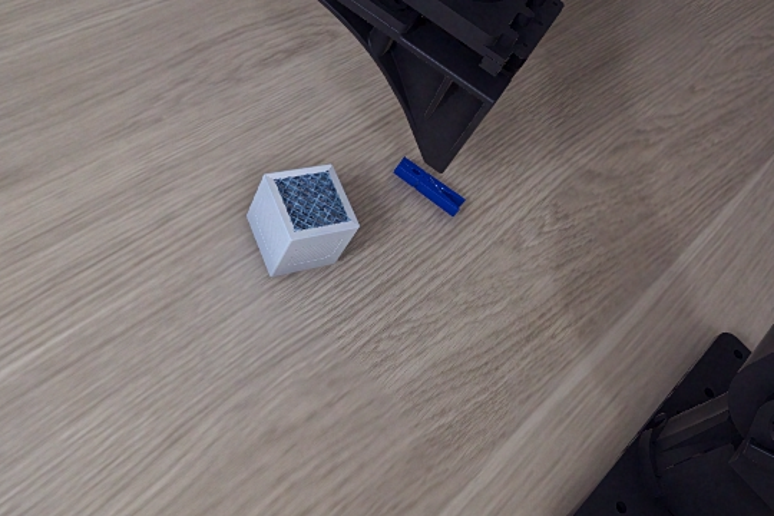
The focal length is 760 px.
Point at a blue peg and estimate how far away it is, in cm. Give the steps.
Position in the image: (426, 187)
Opposite edges: (398, 164), (459, 208)
Span in pixels = √((459 - 398)² + (208 - 164)²) = 75 px
Real span ≈ 4.4 cm
Distance = focal length · real span / span in pixels = 760 · 4.4 / 75 = 44.6 cm
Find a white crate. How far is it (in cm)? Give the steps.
Position in the image: (287, 192)
Opposite edges: (292, 169), (313, 267)
Span in pixels = √((313 - 292)² + (267 - 169)²) = 100 px
Real span ≈ 5.3 cm
Distance = focal length · real span / span in pixels = 760 · 5.3 / 100 = 40.3 cm
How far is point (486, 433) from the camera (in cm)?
38.7
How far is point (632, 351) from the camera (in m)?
0.443
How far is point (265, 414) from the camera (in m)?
0.356
